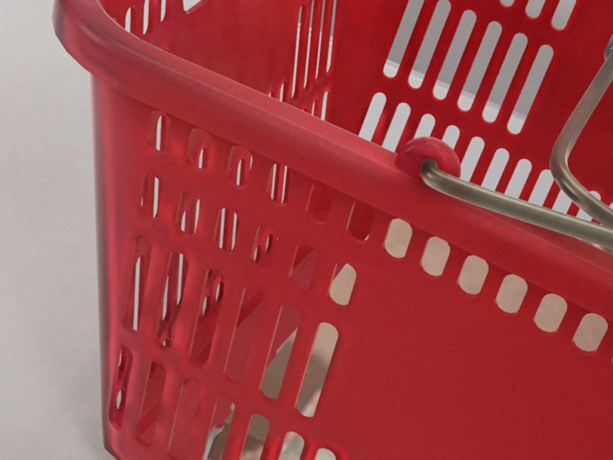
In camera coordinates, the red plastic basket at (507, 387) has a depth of 44 cm.
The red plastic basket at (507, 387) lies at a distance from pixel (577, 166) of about 29 cm.
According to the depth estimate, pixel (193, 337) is 50 cm from the camera.
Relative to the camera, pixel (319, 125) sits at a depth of 41 cm.
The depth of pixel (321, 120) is 41 cm.
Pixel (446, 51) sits 71 cm from the camera.
